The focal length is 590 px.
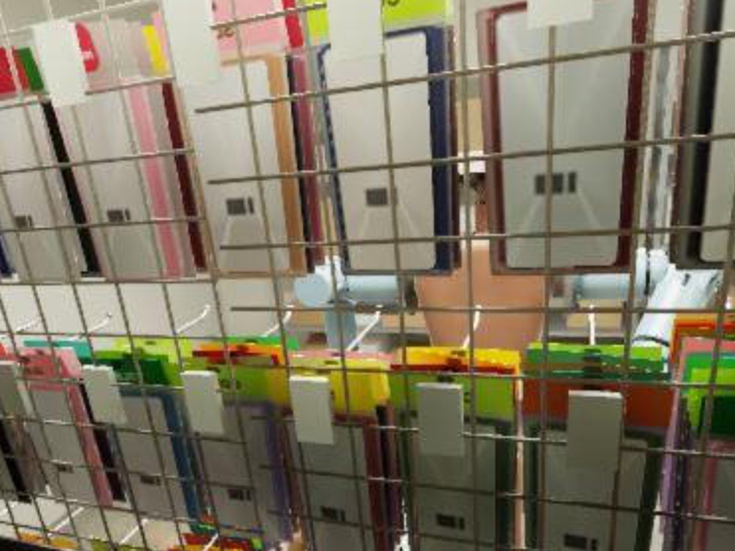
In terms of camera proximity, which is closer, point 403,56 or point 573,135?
point 573,135

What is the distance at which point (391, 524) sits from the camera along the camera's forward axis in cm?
55.6

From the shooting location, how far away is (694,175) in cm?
40.2

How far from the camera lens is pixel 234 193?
502 millimetres

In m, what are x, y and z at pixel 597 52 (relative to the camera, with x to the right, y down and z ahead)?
(0.128, -0.121, 0.368)

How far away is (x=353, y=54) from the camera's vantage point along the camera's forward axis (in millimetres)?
408

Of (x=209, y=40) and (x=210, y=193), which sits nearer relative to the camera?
(x=209, y=40)

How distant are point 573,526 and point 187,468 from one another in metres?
0.393

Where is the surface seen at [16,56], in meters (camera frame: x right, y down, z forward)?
(-0.302, -0.183, 0.525)

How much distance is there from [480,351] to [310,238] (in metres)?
0.178

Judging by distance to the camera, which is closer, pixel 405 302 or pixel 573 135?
pixel 573 135

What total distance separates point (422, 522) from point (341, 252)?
25.9 centimetres

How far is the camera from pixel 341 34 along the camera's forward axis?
0.408 metres

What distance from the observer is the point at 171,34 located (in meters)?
0.444

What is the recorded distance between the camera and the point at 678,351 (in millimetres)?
534

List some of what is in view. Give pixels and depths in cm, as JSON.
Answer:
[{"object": "hanging display rack", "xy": [722, 310], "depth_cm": 37.8}]

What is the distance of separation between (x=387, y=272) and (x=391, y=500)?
8.90 inches

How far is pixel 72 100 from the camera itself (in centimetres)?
48.4
